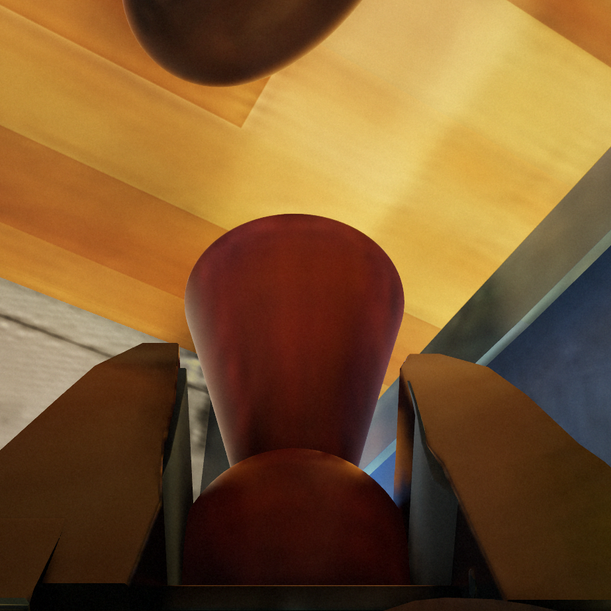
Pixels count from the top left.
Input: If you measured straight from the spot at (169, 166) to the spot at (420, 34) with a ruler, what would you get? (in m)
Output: 0.07 meters.
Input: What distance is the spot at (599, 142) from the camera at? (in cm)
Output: 21 centimeters.
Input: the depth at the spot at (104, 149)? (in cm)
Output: 21 centimeters.
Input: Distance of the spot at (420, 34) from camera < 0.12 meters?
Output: No.
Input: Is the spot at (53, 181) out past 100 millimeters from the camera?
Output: Yes.
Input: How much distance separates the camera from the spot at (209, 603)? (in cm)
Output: 7 centimeters.
